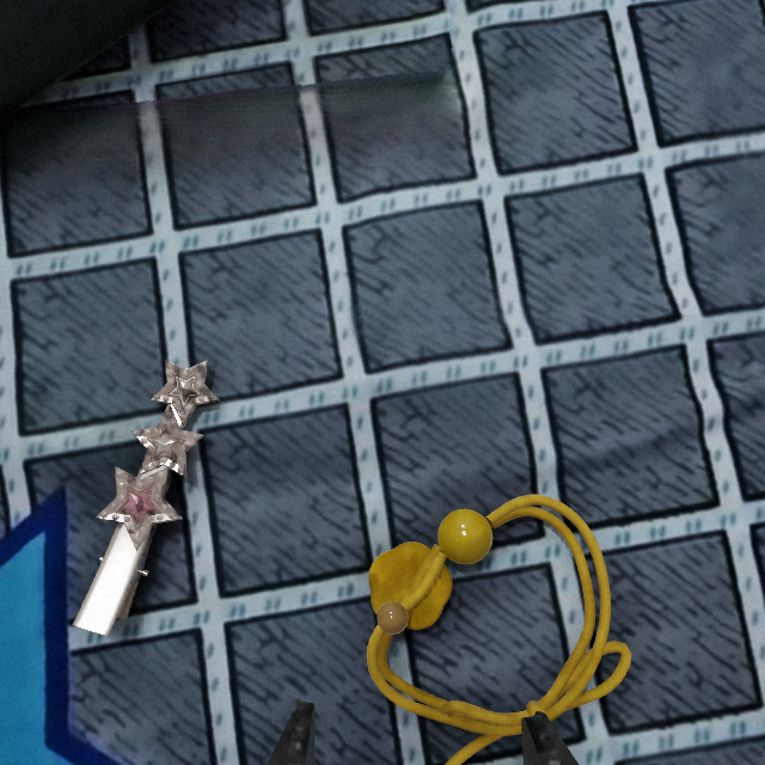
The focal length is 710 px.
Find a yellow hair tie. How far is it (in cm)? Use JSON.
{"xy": [397, 583], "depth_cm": 15.1}
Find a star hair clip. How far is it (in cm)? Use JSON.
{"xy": [123, 563], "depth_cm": 14.9}
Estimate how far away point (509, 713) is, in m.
0.149
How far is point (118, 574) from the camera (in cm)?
14.8
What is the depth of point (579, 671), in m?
0.150
